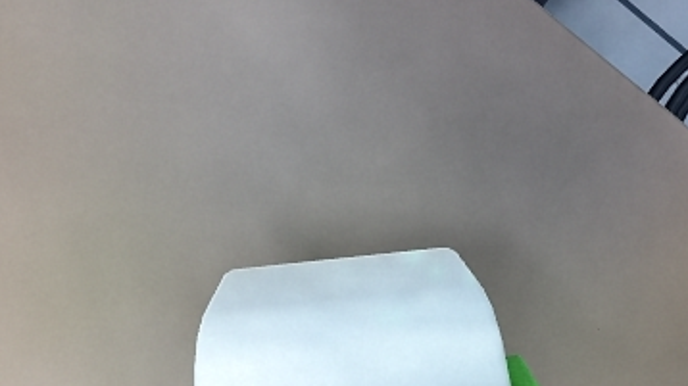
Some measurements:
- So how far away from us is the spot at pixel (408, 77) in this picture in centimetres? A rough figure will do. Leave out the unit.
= 22
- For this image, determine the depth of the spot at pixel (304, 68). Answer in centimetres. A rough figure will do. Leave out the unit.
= 22
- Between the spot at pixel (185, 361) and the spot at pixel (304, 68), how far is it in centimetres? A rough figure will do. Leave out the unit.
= 11
